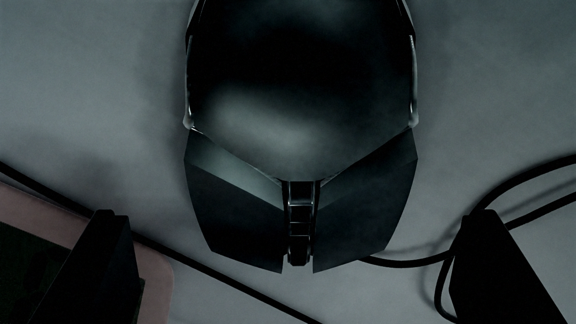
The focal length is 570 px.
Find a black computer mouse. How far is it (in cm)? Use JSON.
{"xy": [342, 155], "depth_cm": 14.5}
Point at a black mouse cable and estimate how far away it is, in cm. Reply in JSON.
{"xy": [166, 250], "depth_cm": 22.5}
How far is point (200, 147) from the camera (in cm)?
14.9
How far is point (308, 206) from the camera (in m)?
0.156
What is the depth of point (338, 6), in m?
0.127
